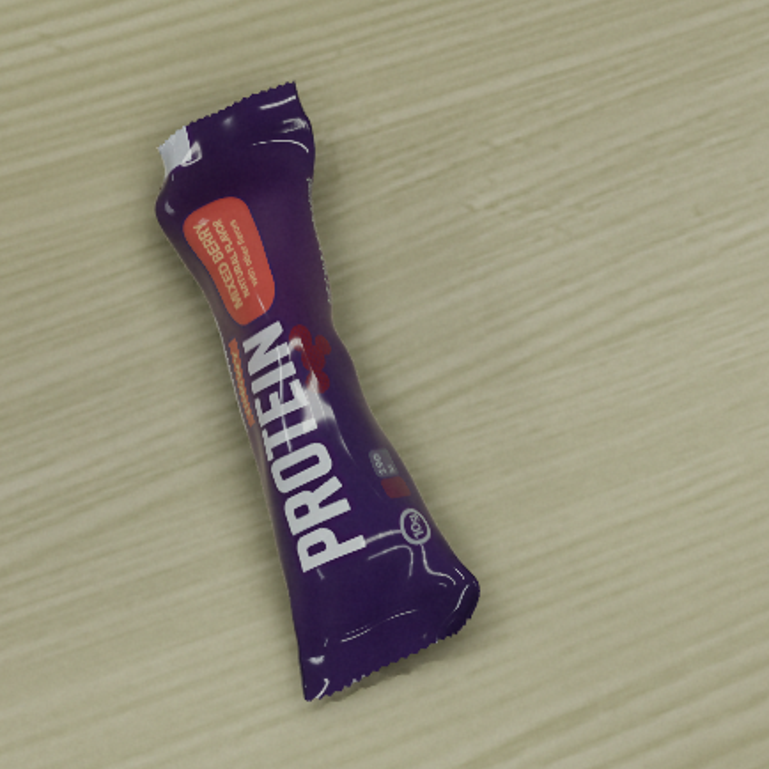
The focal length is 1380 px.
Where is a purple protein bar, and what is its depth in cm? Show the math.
Location: (302, 438)
Edges: (200, 119), (398, 660)
Size in the image = √((398 - 200)² + (660 - 119)²) = 576 px
True size ≈ 14.4 cm
Distance from the camera = focal length · true size / size in the image = 1380 · 14.4 / 576 = 34.5 cm
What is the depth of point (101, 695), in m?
0.322
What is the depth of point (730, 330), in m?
0.358
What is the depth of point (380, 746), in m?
0.319
